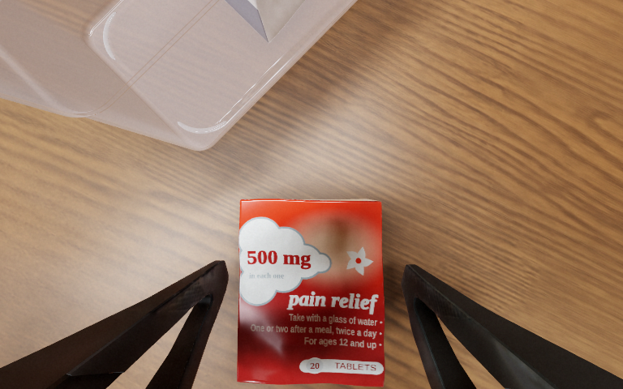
I'd like the distance from the camera to the spot at pixel column 607, row 207.
Answer:
roughly 12.0 centimeters
Is the spot at pixel column 380, row 100 or the spot at pixel column 526, row 342 the nearer one?
Answer:
the spot at pixel column 526, row 342
What's the z-distance of the spot at pixel column 410, row 357 from the camera?
Answer:
roughly 11.9 centimeters
is the spot at pixel column 526, row 246 further away than 6 centimeters from cam
True or false?
Answer:
true
The spot at pixel column 604, row 367 closer than 9 centimeters to the lens? True or false?
Answer:
false
how far away is the spot at pixel column 27, row 315 from the camera in this shot
Answer:
roughly 12.4 centimeters
